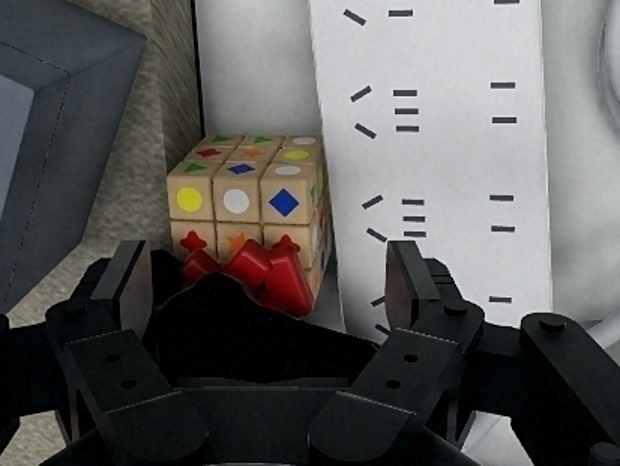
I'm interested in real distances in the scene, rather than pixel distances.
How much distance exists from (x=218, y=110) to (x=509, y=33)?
12.5 cm

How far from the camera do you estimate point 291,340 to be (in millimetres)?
264

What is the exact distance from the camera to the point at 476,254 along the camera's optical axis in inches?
11.40

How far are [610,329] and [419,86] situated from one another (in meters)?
0.11

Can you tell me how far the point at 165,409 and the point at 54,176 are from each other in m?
0.14

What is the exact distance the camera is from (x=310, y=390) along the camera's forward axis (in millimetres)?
135

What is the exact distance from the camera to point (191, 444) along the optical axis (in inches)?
4.23

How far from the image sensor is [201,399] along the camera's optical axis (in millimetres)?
132

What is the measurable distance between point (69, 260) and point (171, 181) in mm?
64

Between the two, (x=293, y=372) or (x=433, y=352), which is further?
(x=293, y=372)

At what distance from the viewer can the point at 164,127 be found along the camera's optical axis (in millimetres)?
275

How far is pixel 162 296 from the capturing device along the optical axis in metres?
0.27

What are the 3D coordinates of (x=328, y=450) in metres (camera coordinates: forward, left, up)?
(0.107, -0.002, -0.030)

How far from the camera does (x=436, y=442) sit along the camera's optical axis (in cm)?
12.3

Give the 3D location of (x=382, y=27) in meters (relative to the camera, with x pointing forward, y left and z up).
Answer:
(0.259, -0.025, 0.072)

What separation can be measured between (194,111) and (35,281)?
9.3 cm

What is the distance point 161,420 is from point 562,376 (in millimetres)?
72

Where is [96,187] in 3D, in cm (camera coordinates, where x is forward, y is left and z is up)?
(28.4, 8.2, 1.8)

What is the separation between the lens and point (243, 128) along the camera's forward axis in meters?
0.32
